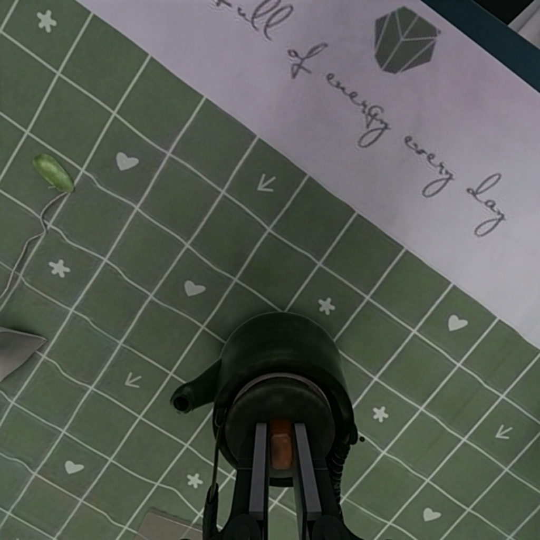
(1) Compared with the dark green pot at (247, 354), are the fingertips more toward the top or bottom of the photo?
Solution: bottom
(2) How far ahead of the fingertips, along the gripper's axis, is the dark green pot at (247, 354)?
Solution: 2.4 cm
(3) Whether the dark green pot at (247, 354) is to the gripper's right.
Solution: no
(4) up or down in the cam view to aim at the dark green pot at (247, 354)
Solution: up
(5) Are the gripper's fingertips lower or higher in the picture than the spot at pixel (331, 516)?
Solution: higher
